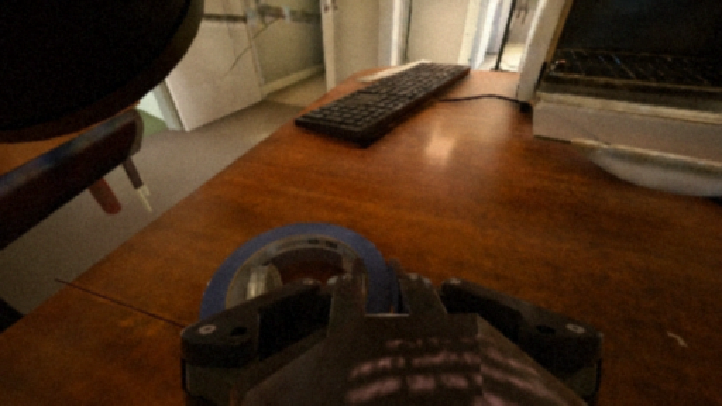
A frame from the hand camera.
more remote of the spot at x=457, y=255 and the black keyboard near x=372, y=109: the black keyboard near x=372, y=109
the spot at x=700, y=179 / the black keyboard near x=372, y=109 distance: 37.5 cm
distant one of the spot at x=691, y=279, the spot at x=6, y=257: the spot at x=6, y=257
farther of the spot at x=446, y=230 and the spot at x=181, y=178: the spot at x=181, y=178
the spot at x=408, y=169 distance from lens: 34.2 cm
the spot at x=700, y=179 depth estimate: 28.6 cm
